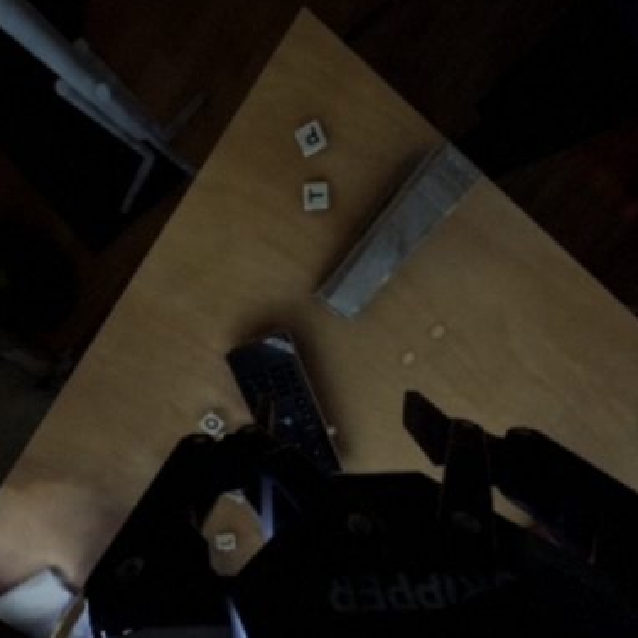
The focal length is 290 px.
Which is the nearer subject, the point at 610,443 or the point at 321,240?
the point at 321,240

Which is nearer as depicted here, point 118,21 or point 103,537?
point 103,537

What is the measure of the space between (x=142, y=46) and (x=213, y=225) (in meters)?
1.02

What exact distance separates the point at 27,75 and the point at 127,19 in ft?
1.10

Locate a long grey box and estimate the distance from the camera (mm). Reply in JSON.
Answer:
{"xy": [394, 232], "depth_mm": 196}

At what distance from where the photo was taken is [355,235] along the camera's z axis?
0.779 ft

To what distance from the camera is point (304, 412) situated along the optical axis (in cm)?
23.5

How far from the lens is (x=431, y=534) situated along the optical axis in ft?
0.23

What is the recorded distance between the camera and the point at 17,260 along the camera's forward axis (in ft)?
2.70

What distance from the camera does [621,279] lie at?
109.6cm

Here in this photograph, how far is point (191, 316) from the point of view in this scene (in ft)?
0.78

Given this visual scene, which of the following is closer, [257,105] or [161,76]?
[257,105]

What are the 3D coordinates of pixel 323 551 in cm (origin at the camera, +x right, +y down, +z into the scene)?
(0.0, 5.4, 6.4)

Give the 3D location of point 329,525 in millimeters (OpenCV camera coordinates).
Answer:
(2, 49, 64)

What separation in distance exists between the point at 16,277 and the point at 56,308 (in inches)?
5.31

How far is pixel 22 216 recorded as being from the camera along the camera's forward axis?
851mm

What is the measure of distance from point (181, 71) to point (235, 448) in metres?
1.13

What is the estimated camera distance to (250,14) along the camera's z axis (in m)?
0.85
